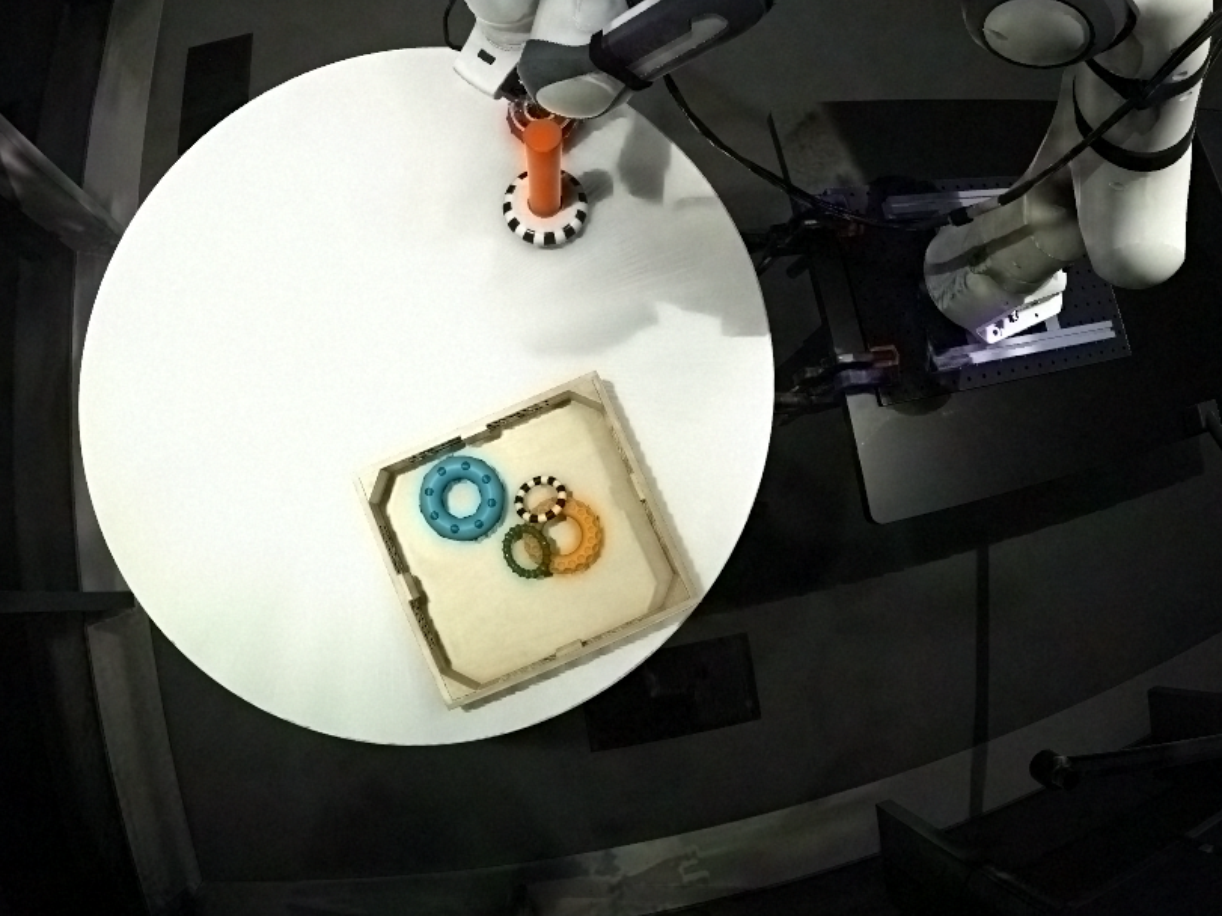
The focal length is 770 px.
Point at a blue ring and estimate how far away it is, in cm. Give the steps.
Location: (449, 525)
Endpoints: (431, 468), (491, 528)
Size in the image = sqrt((491 - 431)**2 + (528 - 468)**2) = 85 px
Actual size ~ 9.5 cm
Distance = focal length * actual size / size in the image = 770 * 9.5 / 85 = 86.1 cm
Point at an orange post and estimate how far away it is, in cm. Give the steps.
Location: (553, 204)
Endpoints: (511, 182), (580, 182)
Size in the image = 580 - 511 = 69 px
Actual size ~ 8.6 cm
Distance = focal length * actual size / size in the image = 770 * 8.6 / 69 = 96.0 cm
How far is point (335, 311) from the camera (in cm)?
90.8
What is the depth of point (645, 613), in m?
0.84
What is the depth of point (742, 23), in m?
0.51
